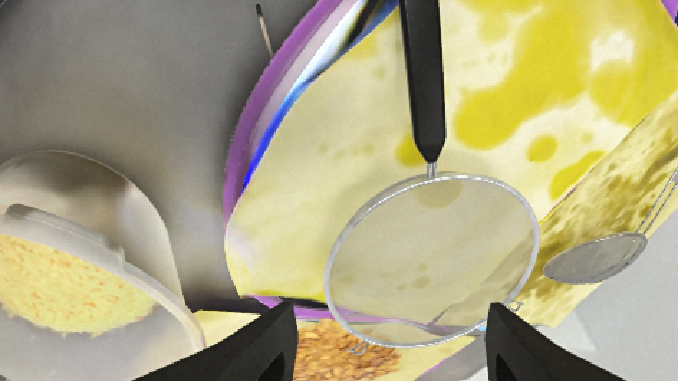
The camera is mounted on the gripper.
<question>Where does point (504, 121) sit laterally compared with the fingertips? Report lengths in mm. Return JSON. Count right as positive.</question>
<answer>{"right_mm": 94}</answer>
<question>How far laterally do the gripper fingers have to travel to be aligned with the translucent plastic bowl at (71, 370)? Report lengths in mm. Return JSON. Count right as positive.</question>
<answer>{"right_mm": -333}</answer>
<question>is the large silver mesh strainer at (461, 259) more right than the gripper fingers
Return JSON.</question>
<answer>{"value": true}</answer>
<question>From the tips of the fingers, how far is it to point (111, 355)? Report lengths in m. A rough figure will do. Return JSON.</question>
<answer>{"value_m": 0.39}</answer>
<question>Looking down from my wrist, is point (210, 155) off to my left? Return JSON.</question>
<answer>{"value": true}</answer>
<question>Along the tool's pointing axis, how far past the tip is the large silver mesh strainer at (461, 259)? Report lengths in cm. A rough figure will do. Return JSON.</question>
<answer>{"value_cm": 27}</answer>
